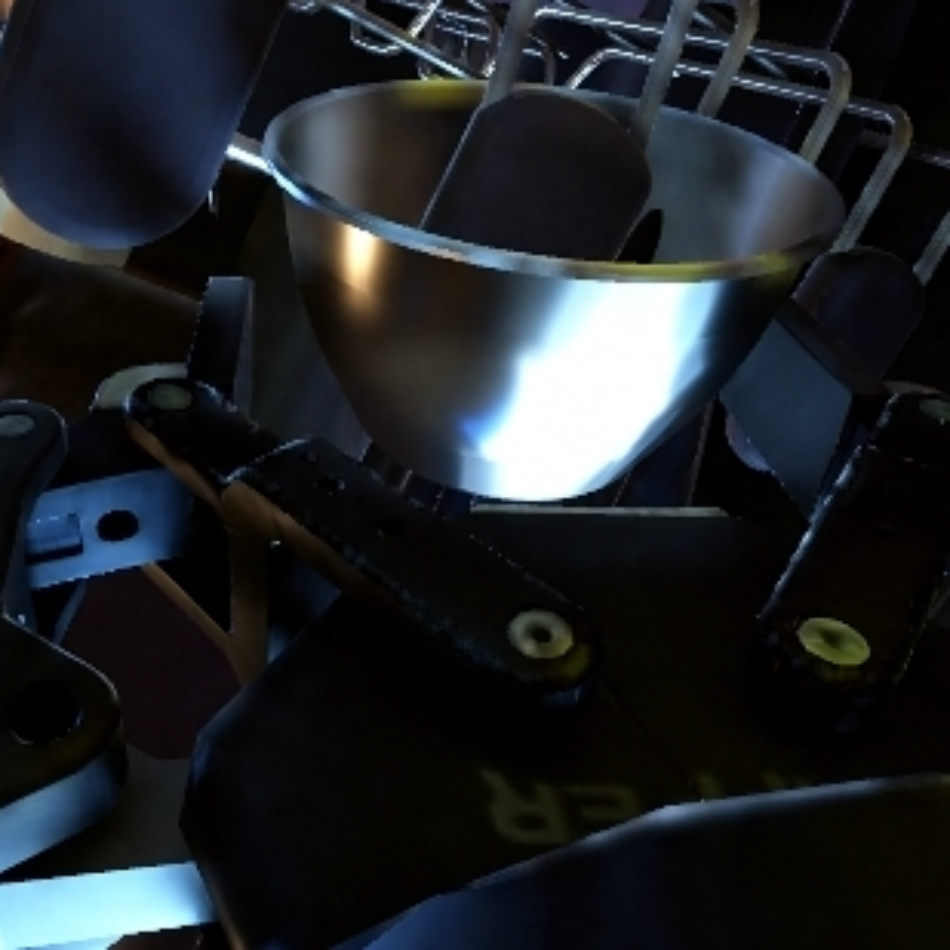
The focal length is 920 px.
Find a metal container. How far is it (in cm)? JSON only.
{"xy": [376, 296], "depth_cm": 13.0}
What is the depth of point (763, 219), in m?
0.162
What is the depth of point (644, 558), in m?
0.098
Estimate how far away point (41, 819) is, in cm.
7.1
